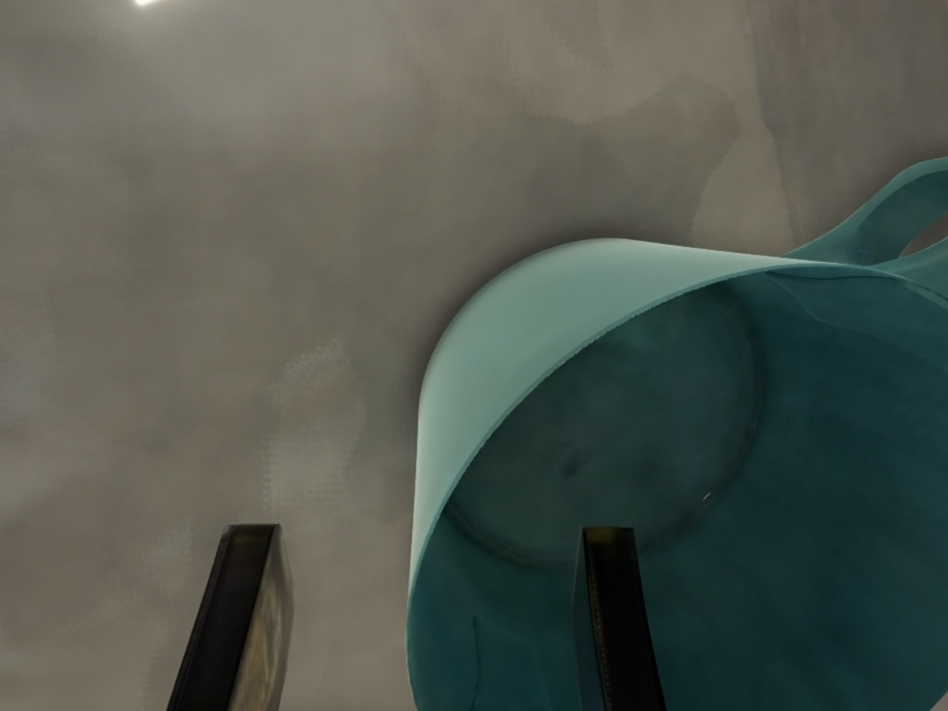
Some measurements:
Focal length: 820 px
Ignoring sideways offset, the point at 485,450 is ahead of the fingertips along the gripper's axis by 39 mm.
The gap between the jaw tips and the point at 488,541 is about 51 mm.
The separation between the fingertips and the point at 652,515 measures 74 mm.
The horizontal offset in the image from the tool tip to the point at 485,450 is 9 mm right.
